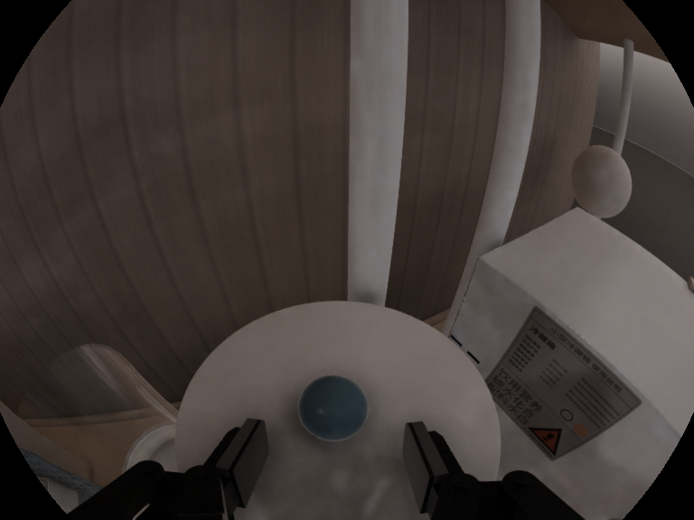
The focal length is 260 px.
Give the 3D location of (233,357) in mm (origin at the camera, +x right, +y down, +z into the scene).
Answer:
(-72, 62, 148)

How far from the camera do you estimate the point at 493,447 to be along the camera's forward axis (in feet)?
0.318

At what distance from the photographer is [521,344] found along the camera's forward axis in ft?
0.603

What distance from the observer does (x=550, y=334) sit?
15.6 cm

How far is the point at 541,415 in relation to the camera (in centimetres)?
16.6

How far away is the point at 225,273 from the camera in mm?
362

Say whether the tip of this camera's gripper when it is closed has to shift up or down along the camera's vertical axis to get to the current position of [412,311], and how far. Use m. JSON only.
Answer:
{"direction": "down", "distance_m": 0.055}

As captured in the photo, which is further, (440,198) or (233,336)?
(440,198)

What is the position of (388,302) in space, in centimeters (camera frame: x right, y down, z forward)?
(9.3, 9.7, 57.8)

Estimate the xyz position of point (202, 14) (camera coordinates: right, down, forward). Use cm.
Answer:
(-16.1, -27.3, 16.6)

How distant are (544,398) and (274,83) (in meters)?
0.436

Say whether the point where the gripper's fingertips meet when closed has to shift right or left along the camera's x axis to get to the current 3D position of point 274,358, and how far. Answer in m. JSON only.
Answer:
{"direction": "left", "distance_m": 0.039}

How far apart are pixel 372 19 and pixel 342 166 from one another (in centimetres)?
26.3

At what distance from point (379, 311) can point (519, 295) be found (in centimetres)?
11.7

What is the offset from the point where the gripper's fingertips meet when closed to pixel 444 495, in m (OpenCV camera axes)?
(0.033, -0.013, -0.045)

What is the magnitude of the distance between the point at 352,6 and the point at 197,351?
0.528 m

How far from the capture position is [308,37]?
23.4cm

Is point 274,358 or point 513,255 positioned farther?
point 513,255

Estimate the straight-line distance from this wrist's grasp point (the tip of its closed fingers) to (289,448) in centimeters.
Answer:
2.9

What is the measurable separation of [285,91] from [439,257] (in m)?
0.468

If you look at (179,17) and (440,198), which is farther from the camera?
(440,198)

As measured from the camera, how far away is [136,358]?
356 millimetres

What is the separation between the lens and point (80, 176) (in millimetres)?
189

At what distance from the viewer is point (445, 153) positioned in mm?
421

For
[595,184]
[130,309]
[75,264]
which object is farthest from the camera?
[595,184]

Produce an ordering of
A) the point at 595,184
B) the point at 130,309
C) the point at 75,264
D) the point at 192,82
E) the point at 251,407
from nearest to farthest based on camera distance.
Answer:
1. the point at 251,407
2. the point at 192,82
3. the point at 75,264
4. the point at 130,309
5. the point at 595,184

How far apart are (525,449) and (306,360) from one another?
265 millimetres
